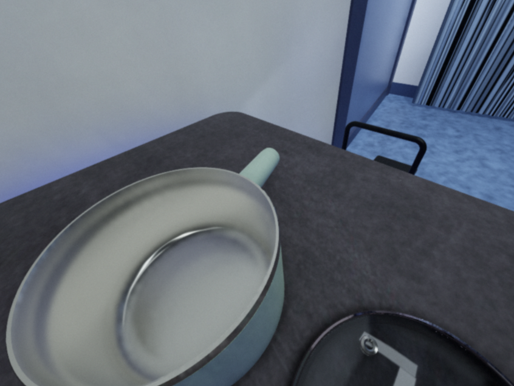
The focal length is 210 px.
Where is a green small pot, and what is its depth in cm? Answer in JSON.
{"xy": [201, 290], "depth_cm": 19.2}
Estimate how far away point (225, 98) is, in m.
0.514
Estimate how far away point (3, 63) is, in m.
0.267
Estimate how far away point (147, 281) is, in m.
0.202
